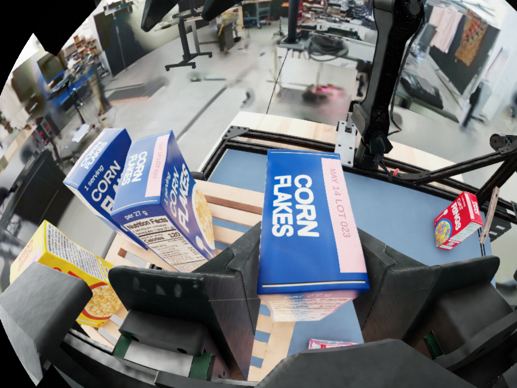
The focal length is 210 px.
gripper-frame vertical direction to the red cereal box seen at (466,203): down
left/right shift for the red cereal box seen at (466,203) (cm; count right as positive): +34.7
